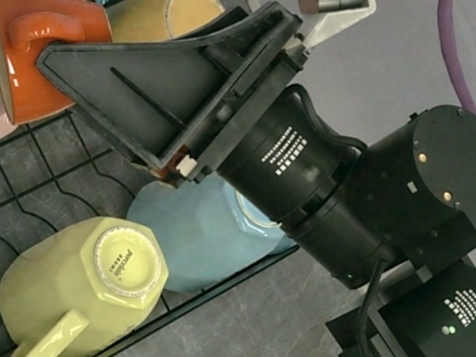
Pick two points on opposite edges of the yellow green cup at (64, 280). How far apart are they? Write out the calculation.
Real size ≈ 8.3 cm
Edges: (44, 240), (100, 351)
Apparent size = √((100 − 44)² + (351 − 240)²) = 124 px
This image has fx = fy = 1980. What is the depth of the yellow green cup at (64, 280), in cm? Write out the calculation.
Depth = focal length × real size / apparent size = 1980 × 8.3 / 124 = 132.5 cm
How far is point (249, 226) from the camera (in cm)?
133.2
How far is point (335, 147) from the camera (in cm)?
100.8
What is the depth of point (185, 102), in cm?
97.1
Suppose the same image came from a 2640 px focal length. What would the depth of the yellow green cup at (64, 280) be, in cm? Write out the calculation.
Depth = focal length × real size / apparent size = 2640 × 8.3 / 124 = 176.7 cm
